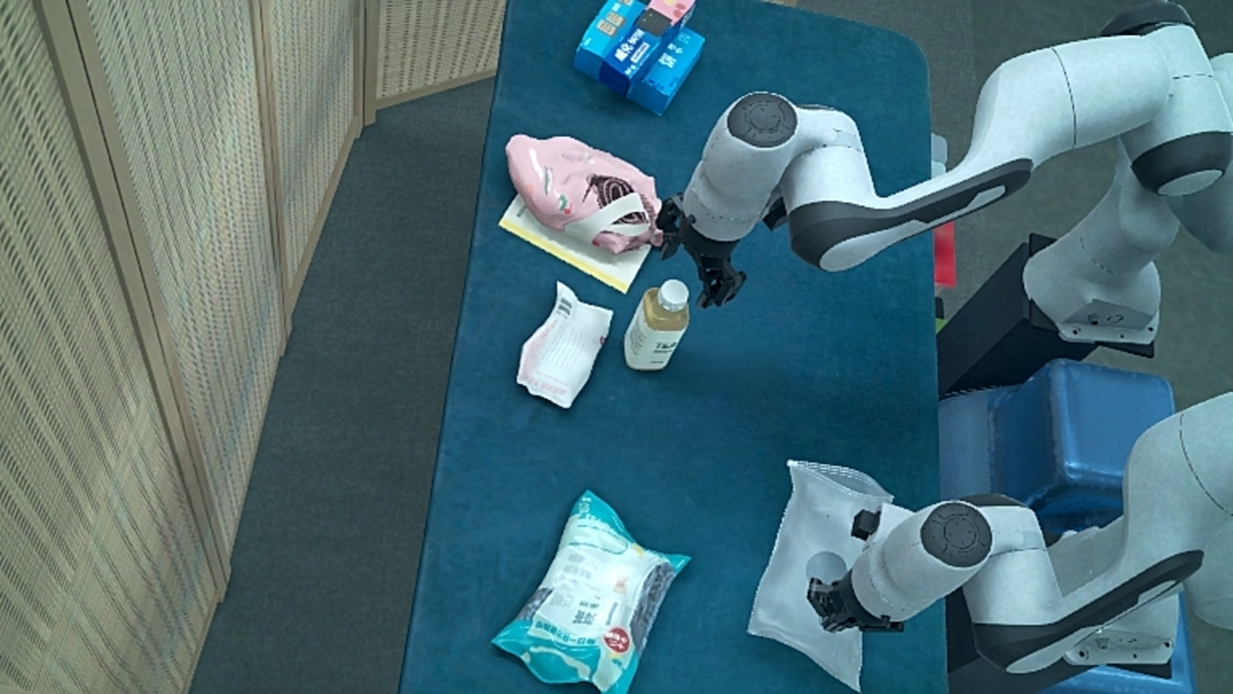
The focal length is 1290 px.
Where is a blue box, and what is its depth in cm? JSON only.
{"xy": [651, 93], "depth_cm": 195.9}
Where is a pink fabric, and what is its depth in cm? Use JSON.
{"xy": [586, 203], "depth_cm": 177.8}
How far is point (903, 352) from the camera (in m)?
1.888
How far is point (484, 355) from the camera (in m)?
1.740
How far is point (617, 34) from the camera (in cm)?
197.4
